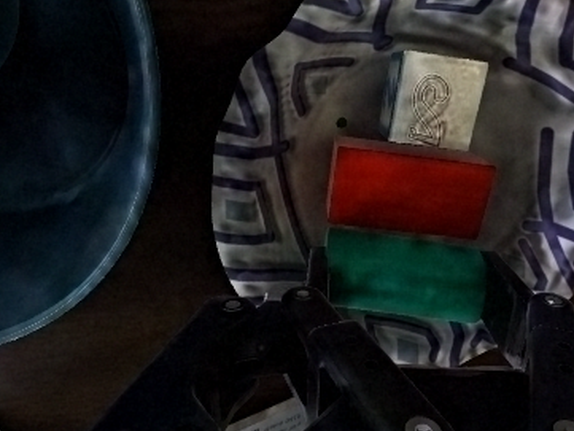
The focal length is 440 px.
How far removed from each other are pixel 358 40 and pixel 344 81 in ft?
0.060

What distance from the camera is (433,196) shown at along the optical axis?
0.161 meters

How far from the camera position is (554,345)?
8.8 centimetres

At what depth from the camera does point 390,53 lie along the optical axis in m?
0.168

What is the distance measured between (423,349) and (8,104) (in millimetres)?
190

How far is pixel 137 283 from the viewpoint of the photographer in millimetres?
215

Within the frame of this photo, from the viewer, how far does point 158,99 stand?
0.121 metres

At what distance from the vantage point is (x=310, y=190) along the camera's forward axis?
0.621ft

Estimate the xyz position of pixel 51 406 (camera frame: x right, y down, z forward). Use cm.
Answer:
(-12.0, 10.2, 24.1)

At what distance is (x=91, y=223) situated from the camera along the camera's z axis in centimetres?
17.0

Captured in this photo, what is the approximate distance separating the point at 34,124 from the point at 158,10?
0.067m

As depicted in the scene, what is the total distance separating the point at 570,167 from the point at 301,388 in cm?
13.2

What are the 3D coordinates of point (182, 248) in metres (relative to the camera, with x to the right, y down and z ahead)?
(-0.045, 0.017, 0.208)

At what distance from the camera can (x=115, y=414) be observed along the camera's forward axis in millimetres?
81
